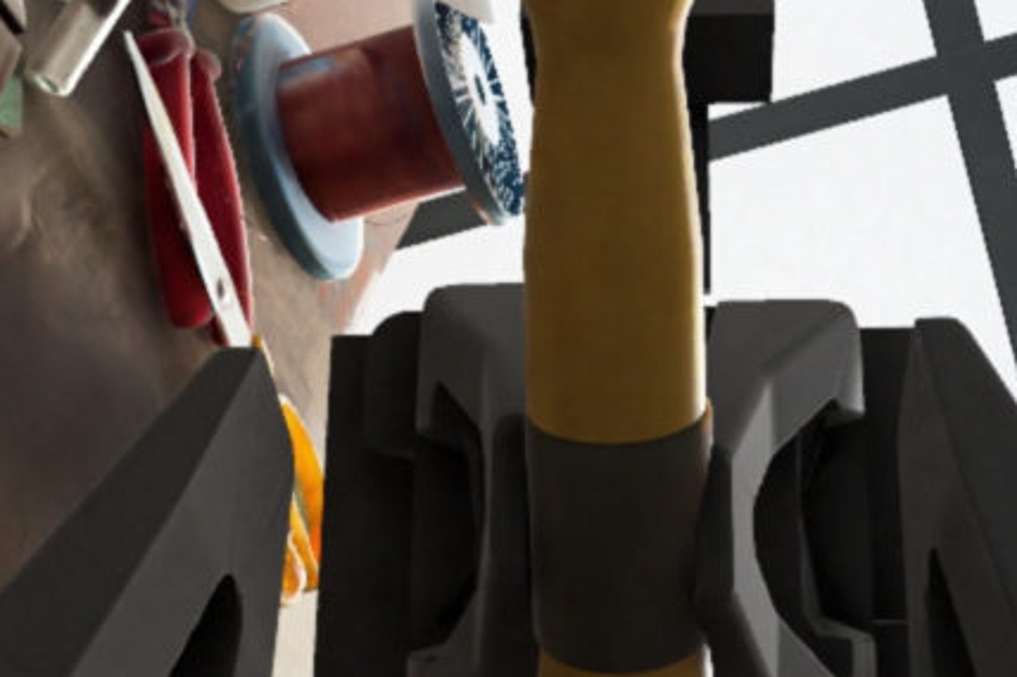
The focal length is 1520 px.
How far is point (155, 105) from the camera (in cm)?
50.0
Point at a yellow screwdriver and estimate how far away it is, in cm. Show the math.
Pixel: (633, 400)
Edge pixels: (532, 132), (689, 129)
Apparent span = √((689 - 532)² + (132 - 129)²) = 157 px
Physical span ≈ 1.4 cm
Depth = focal length · physical span / apparent span = 1520 · 1.4 / 157 = 13.6 cm
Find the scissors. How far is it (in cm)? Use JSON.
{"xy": [224, 305], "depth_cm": 52.8}
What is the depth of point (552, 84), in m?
0.13
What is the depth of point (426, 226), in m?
1.89
